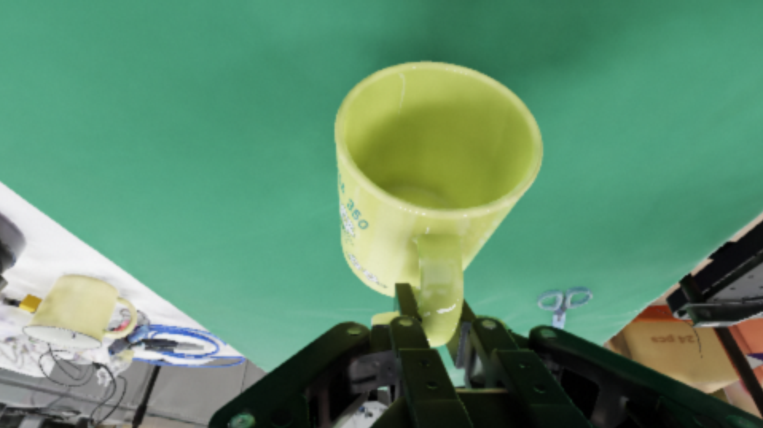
Q: Could you tell me the side and height adjustment to line the gripper up with the blue scissors at column 561, row 312?
A: 10.2 in right, then 6.4 in down
Q: Is the blue scissors at column 561, row 312 beyond where the jaws end up after a 8 in advance along their pointing direction? (Y/N)
A: Y
